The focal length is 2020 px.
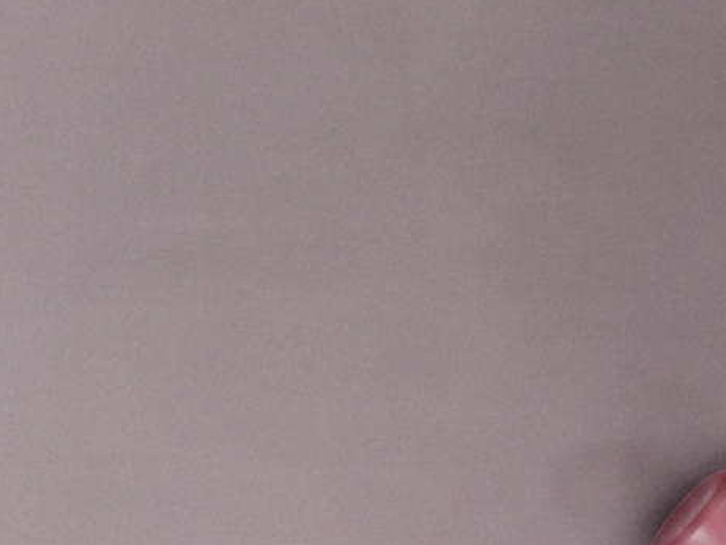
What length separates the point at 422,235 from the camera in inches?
9.14

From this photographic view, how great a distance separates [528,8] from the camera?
0.240 metres

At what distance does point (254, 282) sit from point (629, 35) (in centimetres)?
5.3

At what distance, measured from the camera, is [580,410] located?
229mm

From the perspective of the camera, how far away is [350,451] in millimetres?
225

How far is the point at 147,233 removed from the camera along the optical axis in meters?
0.229

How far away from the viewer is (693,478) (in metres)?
0.228

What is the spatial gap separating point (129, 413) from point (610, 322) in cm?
5.5

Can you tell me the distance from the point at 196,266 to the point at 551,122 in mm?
44

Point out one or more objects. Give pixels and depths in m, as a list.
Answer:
- pink candy (723,537): 0.214 m

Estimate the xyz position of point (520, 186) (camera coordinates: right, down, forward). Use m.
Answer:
(0.018, -0.010, 0.235)

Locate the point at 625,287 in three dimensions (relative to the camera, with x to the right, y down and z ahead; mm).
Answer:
(30, 2, 233)

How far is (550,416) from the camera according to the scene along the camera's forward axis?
22.8cm

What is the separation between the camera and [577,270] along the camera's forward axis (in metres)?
0.233
